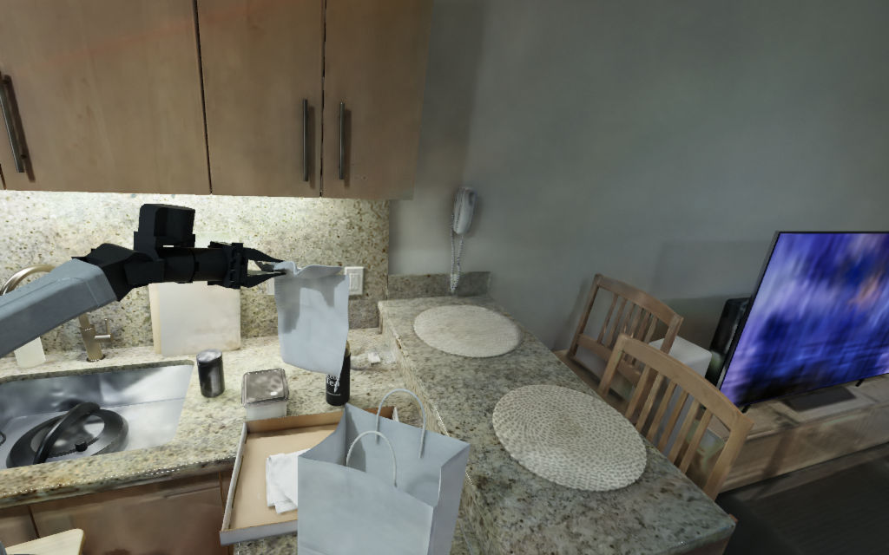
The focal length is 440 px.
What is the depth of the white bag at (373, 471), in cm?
70.2
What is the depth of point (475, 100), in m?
1.59
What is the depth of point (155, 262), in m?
0.64
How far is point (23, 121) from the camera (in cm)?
94.5
